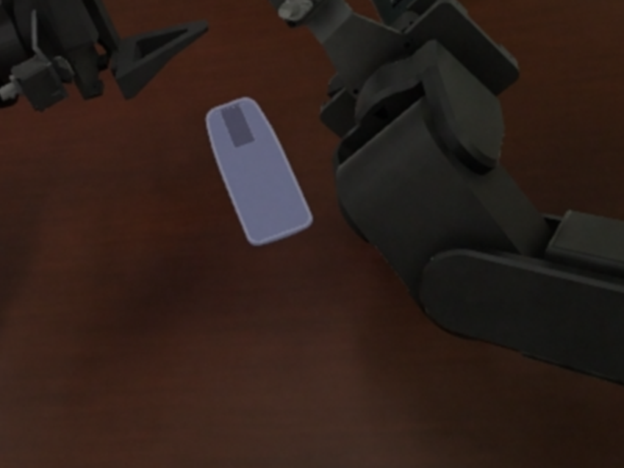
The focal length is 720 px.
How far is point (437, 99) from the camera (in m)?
0.344
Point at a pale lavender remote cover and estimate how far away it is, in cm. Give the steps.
Position in the image: (243, 135)
Opposite edges: (225, 182), (286, 158)
Apparent size = √((286 - 225)² + (182 - 158)²) = 66 px
True size ≈ 5.5 cm
Depth = focal length · true size / apparent size = 720 · 5.5 / 66 = 60.0 cm
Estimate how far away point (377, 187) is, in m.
0.348
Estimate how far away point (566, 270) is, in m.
0.308
